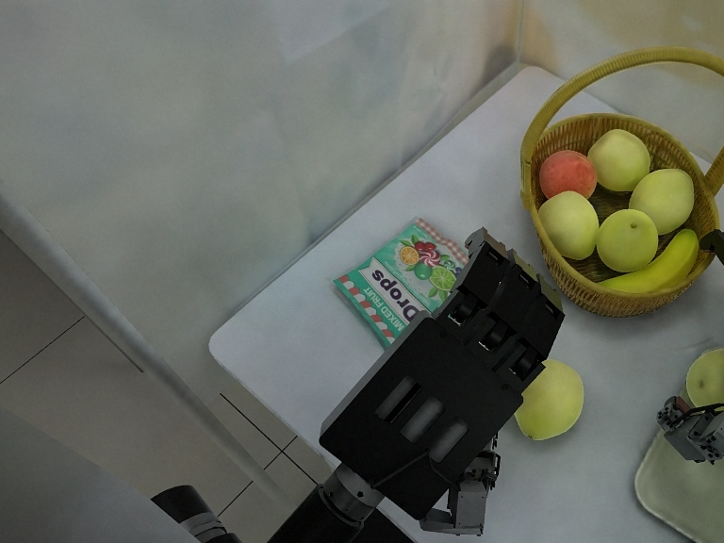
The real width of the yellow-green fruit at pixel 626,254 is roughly 0.069 meters.
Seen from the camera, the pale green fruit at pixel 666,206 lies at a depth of 0.833 meters.
